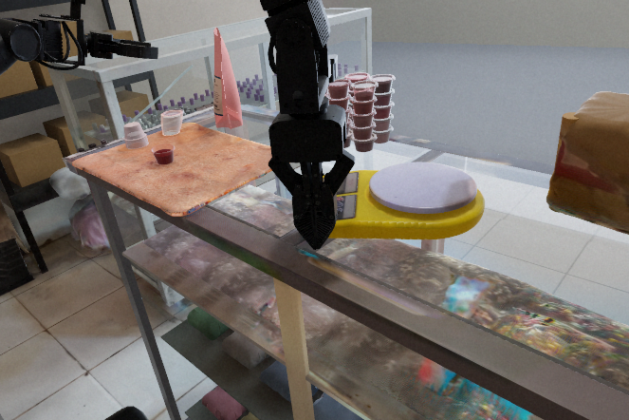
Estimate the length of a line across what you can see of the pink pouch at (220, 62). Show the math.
Actual size ≈ 21.9 cm
Edge pixels: (215, 27), (230, 128)
Size in pixels = √((230 − 215)² + (128 − 27)²) = 102 px
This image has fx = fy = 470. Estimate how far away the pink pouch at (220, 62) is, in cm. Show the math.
Distance = focal length × actual size ÷ size in pixels = 470 × 21.9 ÷ 102 = 100.9 cm
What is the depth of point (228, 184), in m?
0.78
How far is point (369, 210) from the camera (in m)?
0.63
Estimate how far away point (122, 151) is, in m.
0.98
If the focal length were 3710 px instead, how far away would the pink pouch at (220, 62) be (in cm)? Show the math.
Distance = focal length × actual size ÷ size in pixels = 3710 × 21.9 ÷ 102 = 796.6 cm
